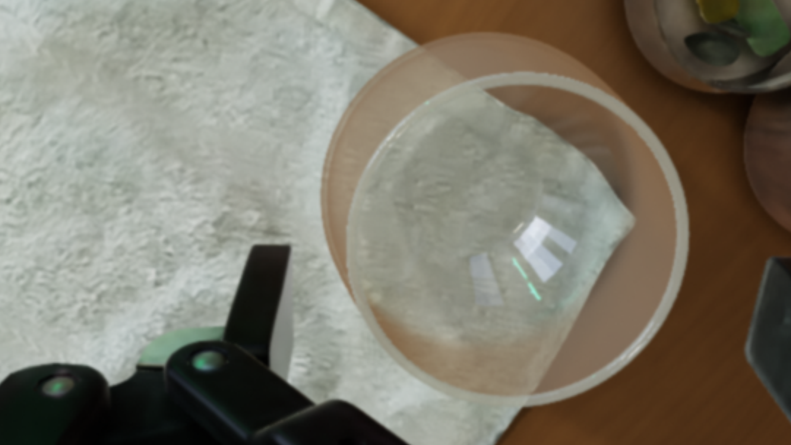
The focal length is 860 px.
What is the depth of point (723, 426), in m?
0.30
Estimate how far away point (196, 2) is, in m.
0.27
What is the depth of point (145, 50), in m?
0.27
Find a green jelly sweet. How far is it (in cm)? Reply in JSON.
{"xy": [766, 40], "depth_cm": 26.0}
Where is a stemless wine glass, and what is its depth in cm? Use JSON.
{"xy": [458, 167], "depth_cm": 27.2}
